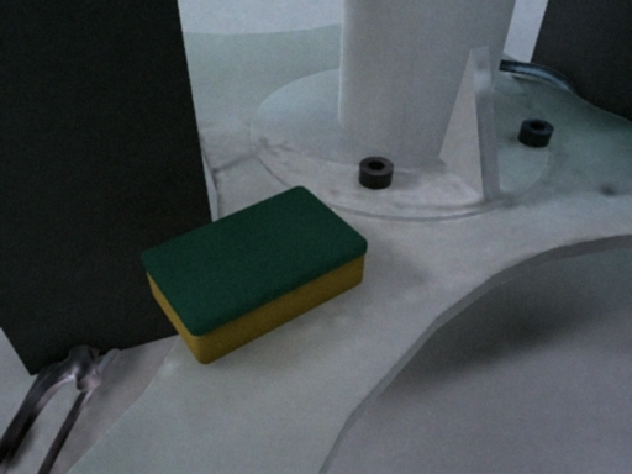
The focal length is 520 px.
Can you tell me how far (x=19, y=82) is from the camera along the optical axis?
242mm

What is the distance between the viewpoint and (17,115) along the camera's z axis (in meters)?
0.251

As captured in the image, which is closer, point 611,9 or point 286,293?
point 286,293

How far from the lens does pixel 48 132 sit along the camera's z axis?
262mm

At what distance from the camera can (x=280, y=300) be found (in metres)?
0.258

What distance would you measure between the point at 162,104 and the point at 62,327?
172 mm

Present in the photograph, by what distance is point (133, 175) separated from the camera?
294 millimetres

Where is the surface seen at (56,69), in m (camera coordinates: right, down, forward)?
(-0.122, -0.079, 0.245)

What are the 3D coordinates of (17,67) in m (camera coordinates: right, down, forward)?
(-0.136, -0.078, 0.238)

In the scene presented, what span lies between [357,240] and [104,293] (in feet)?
0.574

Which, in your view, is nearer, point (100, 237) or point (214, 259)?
point (214, 259)

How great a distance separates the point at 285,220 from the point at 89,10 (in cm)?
13.7

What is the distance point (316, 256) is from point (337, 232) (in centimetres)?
2.2

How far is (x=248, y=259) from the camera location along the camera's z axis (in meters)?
0.265

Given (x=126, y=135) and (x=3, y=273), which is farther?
(x=3, y=273)

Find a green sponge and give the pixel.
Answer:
(290,237)

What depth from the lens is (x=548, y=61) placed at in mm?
509

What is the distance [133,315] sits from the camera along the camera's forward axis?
0.361 meters
